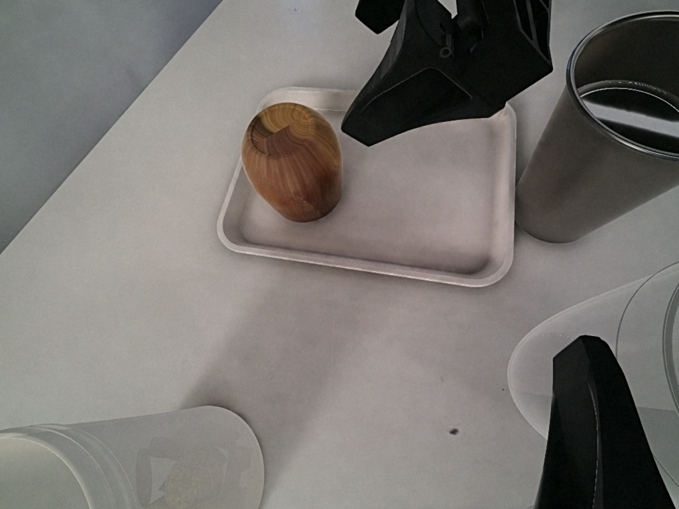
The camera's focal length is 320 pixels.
the brown wooden cup at (275, 163) distance from lens (millimetres): 217
the spot at (590, 378) distance from lens (millimetres): 90
the spot at (557, 107) distance from lens (millimetres): 177
the spot at (294, 505) distance from lens (millimetres): 216
the spot at (477, 322) distance from lens (millimetres): 240
the spot at (619, 489) distance from lens (millimetres): 70
